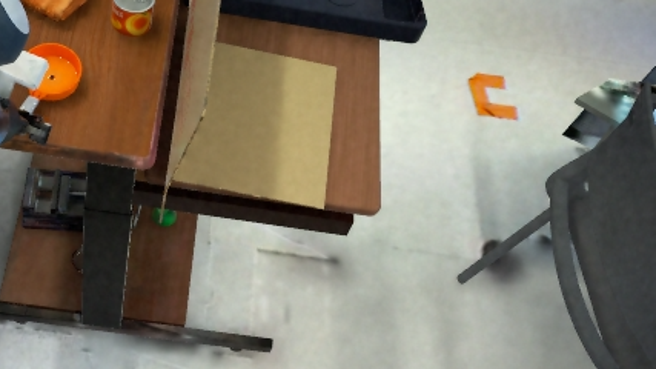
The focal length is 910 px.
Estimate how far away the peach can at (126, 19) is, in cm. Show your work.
True size ≈ 6.2 cm
Endpoints: (112, 17), (151, 23)
Apparent size = √((151 - 112)² + (23 - 17)²) = 39 px
Distance from the camera = focal length · true size / apparent size = 910 · 6.2 / 39 = 144.7 cm
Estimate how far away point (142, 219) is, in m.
2.08
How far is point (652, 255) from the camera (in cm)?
150.0
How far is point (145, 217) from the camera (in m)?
2.09
